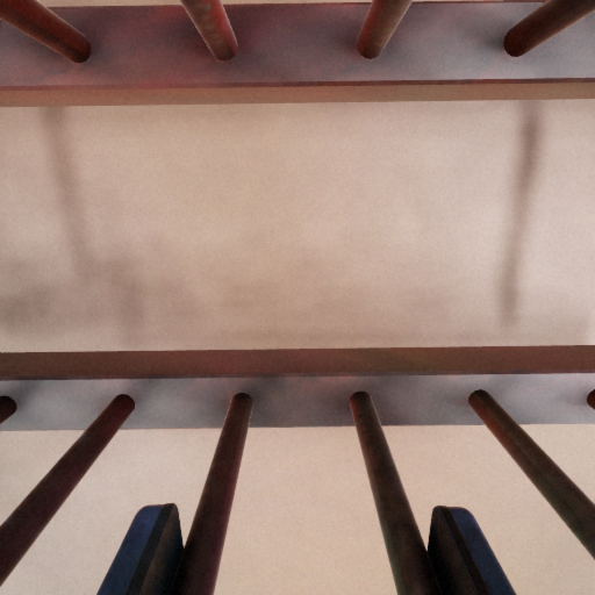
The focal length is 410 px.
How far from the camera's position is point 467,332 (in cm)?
18.8

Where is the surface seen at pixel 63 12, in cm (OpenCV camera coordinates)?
(-6.1, -7.4, 10.7)

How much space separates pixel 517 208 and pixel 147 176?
154 mm

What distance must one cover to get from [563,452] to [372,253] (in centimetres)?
14.4

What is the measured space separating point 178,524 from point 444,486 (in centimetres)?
17.6

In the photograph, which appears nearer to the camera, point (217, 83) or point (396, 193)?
point (217, 83)

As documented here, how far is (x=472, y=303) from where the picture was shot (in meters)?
0.184

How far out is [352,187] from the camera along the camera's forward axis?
0.169 meters

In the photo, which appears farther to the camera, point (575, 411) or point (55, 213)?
point (55, 213)

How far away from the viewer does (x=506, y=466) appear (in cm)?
20.9

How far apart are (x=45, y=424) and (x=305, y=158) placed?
5.29 inches

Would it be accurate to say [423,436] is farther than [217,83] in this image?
Yes

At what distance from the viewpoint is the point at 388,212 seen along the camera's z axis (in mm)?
172

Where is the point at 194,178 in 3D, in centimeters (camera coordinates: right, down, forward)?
(-4.2, -4.8, 16.7)

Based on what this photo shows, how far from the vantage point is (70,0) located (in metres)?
0.148

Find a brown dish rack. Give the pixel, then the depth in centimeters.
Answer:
(245,398), 13.1 centimeters

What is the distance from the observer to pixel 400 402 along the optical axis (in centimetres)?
13.5

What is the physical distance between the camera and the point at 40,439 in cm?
20.0
